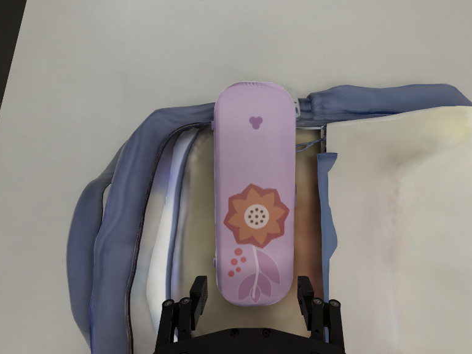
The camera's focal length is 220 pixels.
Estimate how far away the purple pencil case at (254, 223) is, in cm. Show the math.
Physical span ≈ 21.9 cm
Edge pixels: (253, 81), (255, 305)
Apparent span = √((255 - 253)² + (305 - 81)²) = 224 px
Depth = focal length × physical span / apparent span = 220 × 21.9 / 224 = 21.5 cm
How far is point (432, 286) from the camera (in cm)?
17.2
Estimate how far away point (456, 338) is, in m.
0.162
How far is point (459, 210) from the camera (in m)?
0.176
